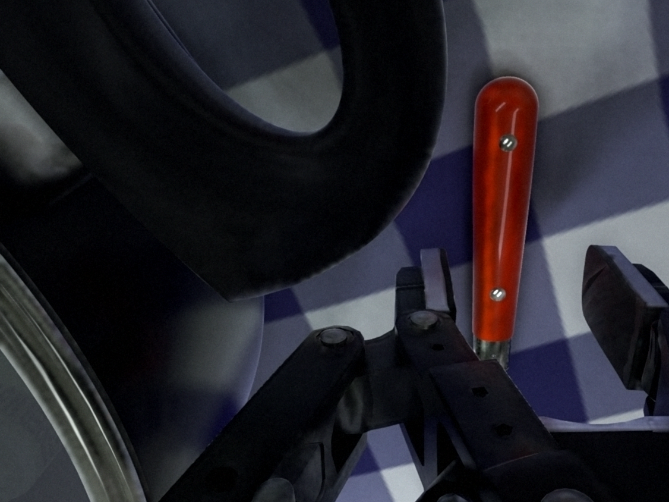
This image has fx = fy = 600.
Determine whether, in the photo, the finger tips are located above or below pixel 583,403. The finger tips appear above pixel 583,403 in the photo.
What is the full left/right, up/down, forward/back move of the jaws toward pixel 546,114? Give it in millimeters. Move the gripper 12 millimetres right, 39 millimetres up and 28 millimetres forward.
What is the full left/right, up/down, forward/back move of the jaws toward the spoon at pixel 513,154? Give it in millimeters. Move the gripper 1 millimetre right, 30 millimetres up and 16 millimetres forward.
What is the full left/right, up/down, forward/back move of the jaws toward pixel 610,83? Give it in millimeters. Move the gripper 29 millimetres right, 48 millimetres up and 26 millimetres forward.
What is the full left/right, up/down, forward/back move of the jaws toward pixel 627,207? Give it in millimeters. Move the gripper 41 millimetres right, 10 millimetres up and 28 millimetres forward.
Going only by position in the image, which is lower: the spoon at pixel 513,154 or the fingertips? The fingertips are lower in the image.
